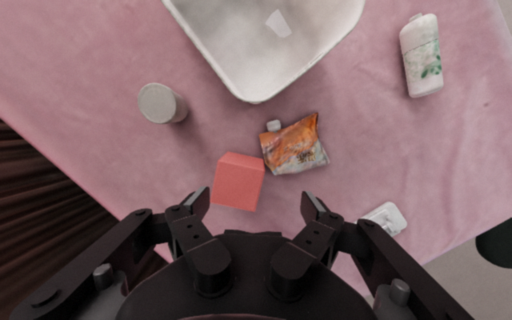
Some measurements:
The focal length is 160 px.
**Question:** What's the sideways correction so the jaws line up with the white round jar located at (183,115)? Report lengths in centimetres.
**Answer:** 12.4 to the left

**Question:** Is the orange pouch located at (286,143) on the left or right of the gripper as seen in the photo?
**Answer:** right

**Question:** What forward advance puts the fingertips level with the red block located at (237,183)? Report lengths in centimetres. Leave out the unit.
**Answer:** 7.6

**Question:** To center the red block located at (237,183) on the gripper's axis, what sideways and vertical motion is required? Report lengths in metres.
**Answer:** 0.029 to the left / 0.017 down

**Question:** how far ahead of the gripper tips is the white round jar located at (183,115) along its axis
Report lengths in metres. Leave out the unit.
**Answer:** 0.129

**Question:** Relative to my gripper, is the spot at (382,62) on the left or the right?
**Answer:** right

